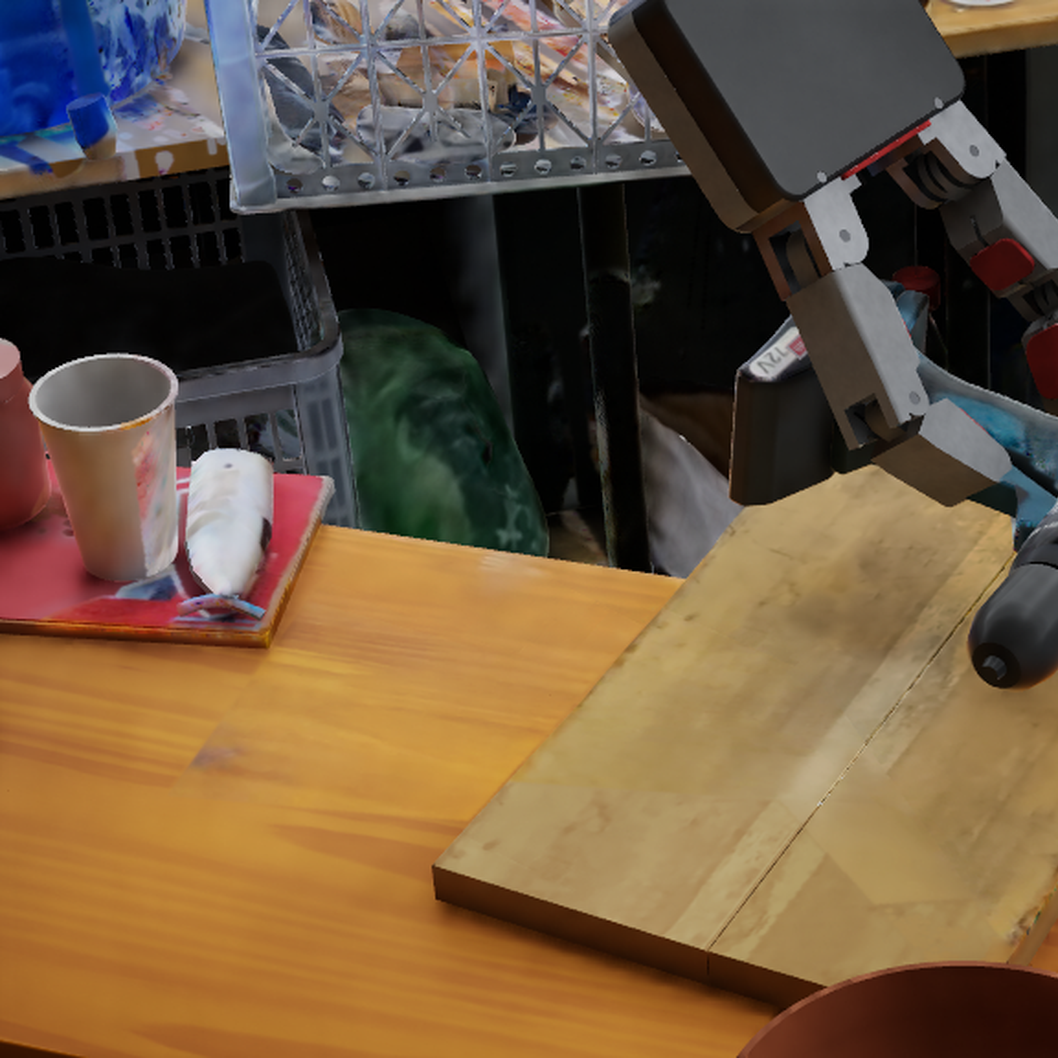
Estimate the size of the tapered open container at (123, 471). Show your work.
Real size ≈ 10.7 cm
Edges: (103, 354), (103, 578)
Size in pixels = 578 - 354 = 224 px
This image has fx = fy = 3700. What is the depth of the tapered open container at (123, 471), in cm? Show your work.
Distance from the camera = focal length × real size / size in pixels = 3700 × 10.7 / 224 = 176.7 cm
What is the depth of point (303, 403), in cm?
233.8
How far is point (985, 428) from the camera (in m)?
1.642
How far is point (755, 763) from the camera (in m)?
1.613
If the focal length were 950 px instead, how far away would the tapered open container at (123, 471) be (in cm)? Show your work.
Distance from the camera = focal length × real size / size in pixels = 950 × 10.7 / 224 = 45.4 cm
